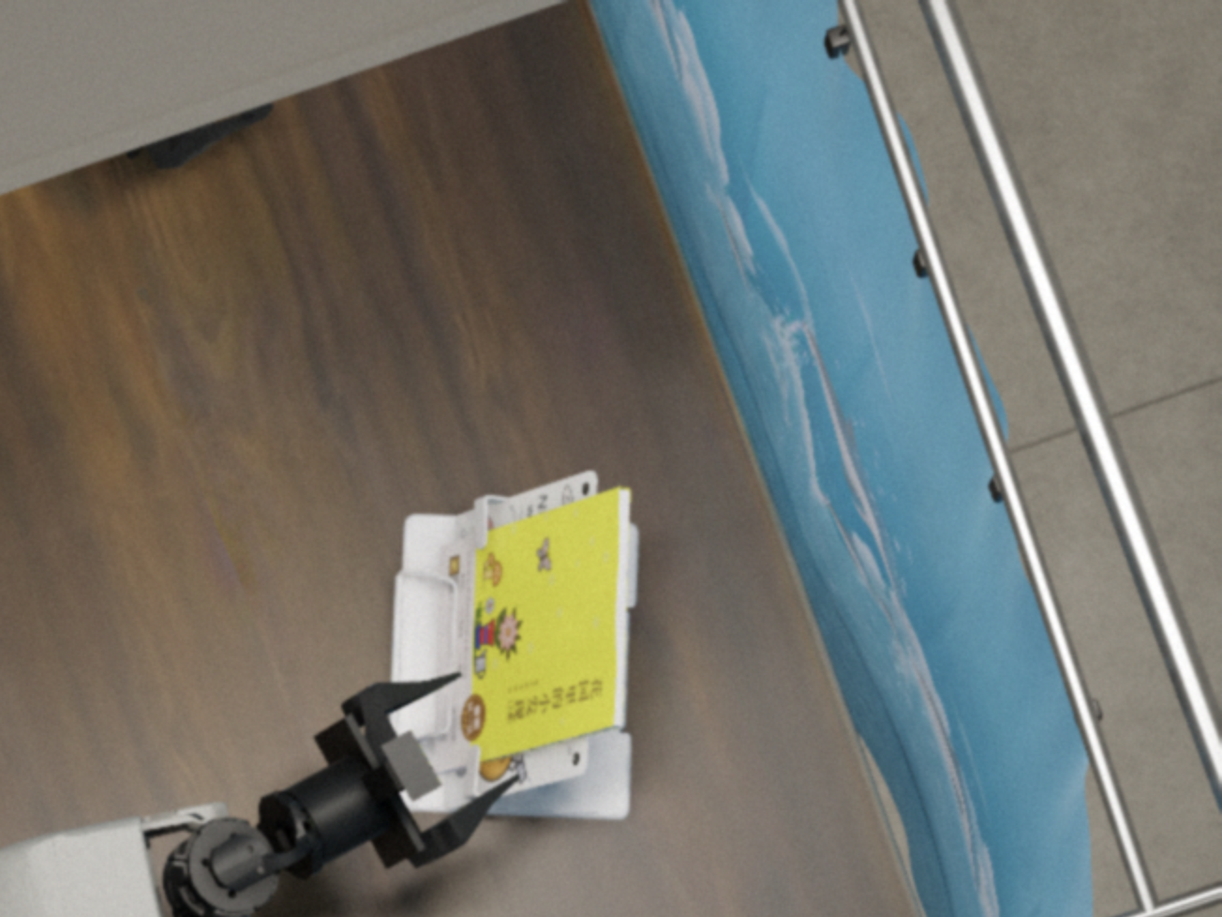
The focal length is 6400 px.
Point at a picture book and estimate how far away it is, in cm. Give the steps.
Position in the image: (572, 610)
Opposite edges: (528, 751), (535, 516)
Apparent size = √((535 - 528)² + (751 - 516)²) = 235 px
True size ≈ 16.4 cm
Distance from the camera = focal length · true size / apparent size = 6400 · 16.4 / 235 = 446.6 cm
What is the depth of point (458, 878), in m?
4.464
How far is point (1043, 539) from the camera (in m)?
5.263
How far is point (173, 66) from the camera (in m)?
2.569
